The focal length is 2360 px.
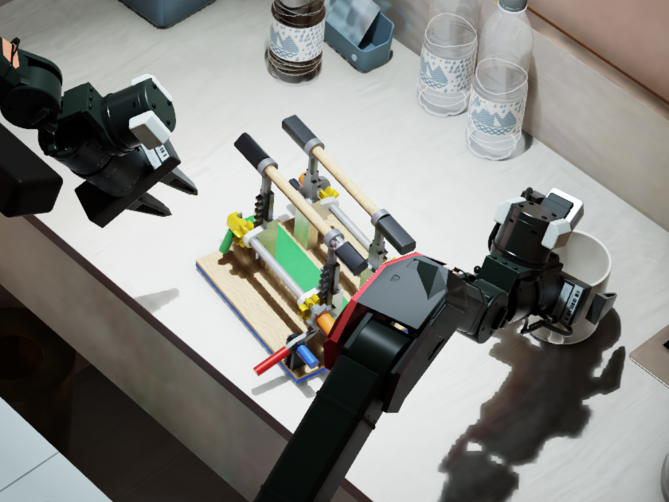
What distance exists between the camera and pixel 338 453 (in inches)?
81.98

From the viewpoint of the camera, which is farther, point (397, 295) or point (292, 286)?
point (292, 286)

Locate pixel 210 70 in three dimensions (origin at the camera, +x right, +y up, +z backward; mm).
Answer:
(-148, 215, -2815)

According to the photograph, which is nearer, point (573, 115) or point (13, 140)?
point (13, 140)

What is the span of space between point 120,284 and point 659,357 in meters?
0.59

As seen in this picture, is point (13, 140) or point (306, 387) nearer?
point (13, 140)

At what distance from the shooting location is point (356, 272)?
94.04 inches

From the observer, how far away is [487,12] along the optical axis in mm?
2722

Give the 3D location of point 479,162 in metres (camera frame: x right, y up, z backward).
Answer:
(0.168, 0.102, -2.733)

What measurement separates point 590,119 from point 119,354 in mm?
594

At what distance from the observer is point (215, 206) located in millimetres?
2655

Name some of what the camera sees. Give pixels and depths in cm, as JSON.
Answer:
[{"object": "clear bottle", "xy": [444, 29], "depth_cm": 268.9}]

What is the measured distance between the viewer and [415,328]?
2.10m

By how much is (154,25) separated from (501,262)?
0.74m

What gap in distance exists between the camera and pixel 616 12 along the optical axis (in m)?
2.59

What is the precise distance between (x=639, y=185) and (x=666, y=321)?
0.588 ft

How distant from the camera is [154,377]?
260.9 centimetres

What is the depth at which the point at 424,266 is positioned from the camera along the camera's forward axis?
2.13 meters
